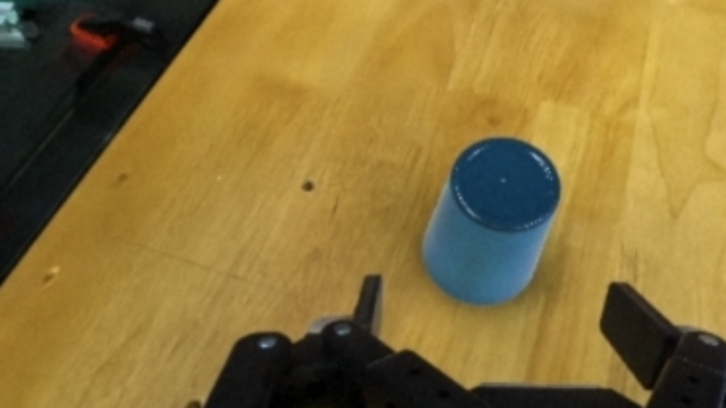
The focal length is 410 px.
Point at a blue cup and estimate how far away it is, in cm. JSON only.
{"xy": [521, 204], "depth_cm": 19.8}
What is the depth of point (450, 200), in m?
0.204
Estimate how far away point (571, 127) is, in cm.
32.3
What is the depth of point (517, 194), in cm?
20.0
